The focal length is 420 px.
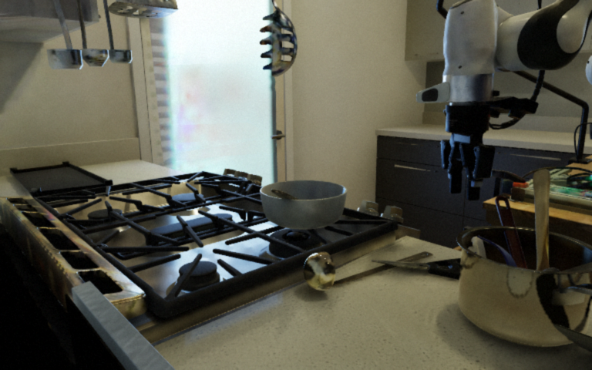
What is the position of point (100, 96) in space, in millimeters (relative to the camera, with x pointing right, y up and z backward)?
(-842, 380, -1811)

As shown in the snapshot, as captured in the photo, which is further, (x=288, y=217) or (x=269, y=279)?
(x=288, y=217)

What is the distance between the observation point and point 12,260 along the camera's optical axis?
90.0 cm

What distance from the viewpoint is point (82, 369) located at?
1.478ft

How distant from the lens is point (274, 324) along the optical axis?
57.3 cm

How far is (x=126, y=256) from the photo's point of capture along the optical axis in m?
0.760

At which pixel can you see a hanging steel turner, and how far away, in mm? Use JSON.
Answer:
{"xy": [163, 7], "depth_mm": 467}

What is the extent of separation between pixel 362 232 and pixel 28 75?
1517 mm

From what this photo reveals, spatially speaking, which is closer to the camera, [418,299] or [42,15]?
[418,299]

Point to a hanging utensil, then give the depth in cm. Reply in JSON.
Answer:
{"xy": [277, 26], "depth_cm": 59.1}

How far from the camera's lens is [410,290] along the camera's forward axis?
0.660 meters

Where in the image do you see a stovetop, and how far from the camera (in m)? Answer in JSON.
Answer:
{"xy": [238, 197], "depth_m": 1.061}

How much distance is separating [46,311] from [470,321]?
0.658m

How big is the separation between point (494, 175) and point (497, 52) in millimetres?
623

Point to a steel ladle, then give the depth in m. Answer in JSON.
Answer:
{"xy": [317, 262], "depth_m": 0.639}

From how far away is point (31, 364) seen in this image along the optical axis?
82.2 cm

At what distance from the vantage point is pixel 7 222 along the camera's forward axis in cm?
94.8

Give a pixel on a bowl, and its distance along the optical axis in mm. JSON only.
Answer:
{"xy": [307, 213], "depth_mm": 782}

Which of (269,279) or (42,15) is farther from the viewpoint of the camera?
(42,15)

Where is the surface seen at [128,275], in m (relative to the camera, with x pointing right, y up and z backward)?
(-0.247, -0.133, -0.618)

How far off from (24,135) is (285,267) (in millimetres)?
1475

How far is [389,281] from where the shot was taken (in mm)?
692
